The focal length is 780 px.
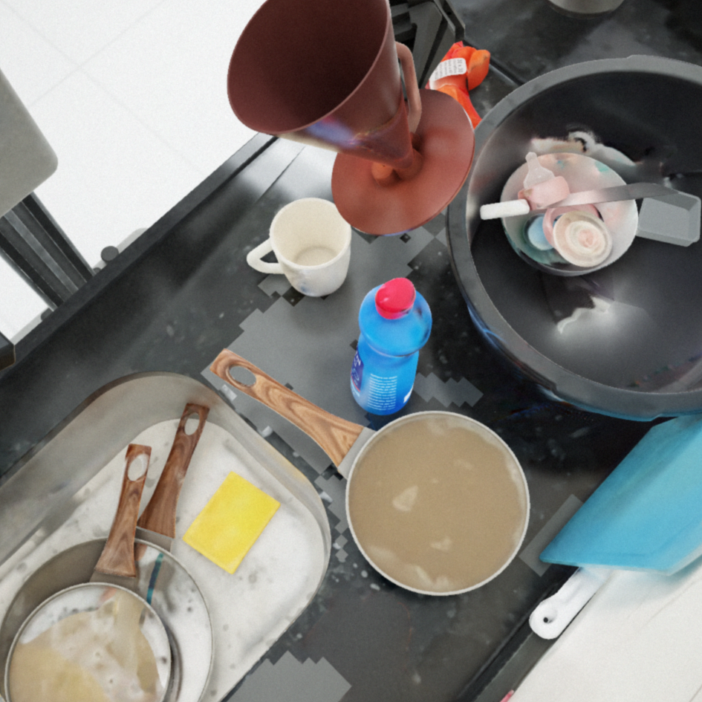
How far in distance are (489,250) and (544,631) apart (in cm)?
42.9

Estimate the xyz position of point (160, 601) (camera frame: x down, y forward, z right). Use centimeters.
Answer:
(29.7, 92.5, -22.7)

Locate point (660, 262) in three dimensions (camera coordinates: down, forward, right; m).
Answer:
(-0.103, 0.908, 0.360)

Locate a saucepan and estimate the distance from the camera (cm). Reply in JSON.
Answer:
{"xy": [57, 665], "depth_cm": 89.3}

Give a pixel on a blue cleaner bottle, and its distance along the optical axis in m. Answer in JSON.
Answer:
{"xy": [385, 338], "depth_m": 0.661}

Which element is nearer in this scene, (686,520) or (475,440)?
(686,520)

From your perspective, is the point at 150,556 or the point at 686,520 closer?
the point at 686,520

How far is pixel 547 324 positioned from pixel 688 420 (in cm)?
19.5

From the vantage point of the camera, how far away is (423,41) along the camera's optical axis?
661 mm

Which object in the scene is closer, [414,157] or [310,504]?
[414,157]

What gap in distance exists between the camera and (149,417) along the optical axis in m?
1.01

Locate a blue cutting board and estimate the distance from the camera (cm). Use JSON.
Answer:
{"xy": [680, 455], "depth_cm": 68.3}

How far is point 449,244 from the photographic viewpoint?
765 millimetres

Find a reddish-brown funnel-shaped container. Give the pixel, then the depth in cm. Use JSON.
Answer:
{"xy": [313, 45], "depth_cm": 59.8}

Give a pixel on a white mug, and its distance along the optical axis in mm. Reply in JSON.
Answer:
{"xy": [320, 243], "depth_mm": 916}

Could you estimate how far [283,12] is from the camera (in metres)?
0.58

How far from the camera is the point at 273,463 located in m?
0.98

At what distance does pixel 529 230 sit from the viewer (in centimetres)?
91.5

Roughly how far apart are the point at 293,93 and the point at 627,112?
446mm

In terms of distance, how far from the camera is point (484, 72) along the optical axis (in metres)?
1.00

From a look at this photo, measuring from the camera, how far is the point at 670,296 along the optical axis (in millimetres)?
894

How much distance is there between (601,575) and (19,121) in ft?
2.56

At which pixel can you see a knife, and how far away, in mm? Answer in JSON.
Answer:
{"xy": [605, 192], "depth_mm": 886}
